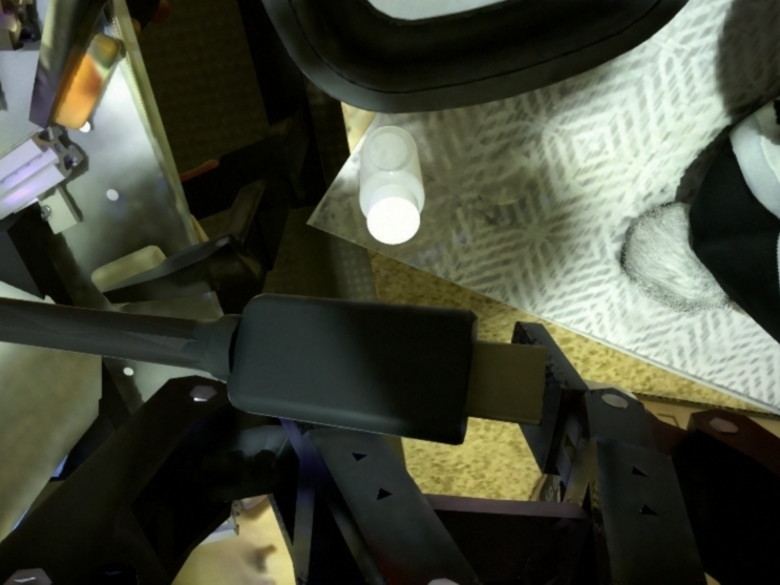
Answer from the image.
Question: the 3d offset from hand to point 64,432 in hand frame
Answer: 17.0cm to the left, 12.6cm down and 14.5cm forward

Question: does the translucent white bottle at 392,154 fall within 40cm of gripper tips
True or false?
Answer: true

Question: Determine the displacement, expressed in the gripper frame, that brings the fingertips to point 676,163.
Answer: 18.5cm to the right, 0.9cm up and 22.3cm forward

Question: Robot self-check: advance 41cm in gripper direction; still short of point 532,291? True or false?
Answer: false

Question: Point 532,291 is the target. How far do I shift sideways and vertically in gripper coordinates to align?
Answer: 11.7cm to the right and 8.3cm down

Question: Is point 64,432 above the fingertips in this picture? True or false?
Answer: false

